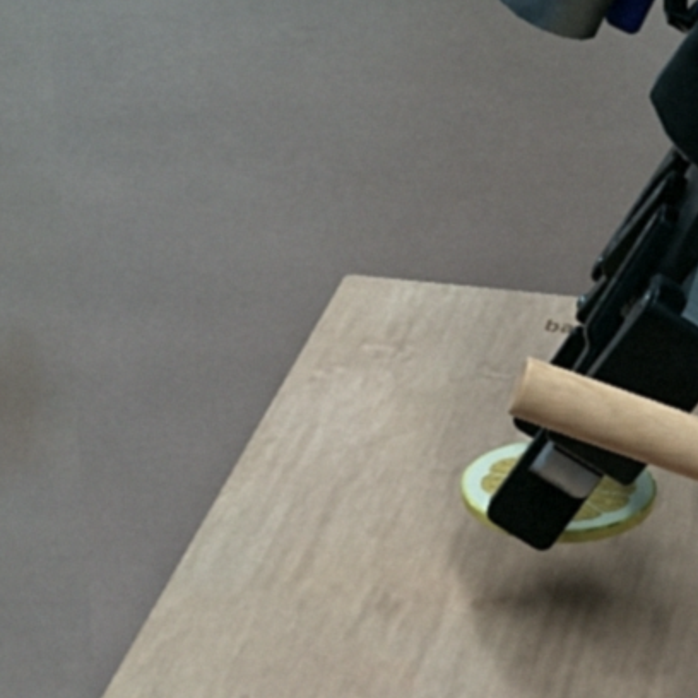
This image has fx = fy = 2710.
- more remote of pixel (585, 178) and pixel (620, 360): pixel (585, 178)
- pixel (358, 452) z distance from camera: 901 mm
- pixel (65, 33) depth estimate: 1323 mm
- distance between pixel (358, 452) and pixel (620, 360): 205 mm
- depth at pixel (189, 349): 1011 mm
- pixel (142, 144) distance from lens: 1194 mm
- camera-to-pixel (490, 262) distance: 1081 mm
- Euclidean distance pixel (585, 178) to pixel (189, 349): 230 mm
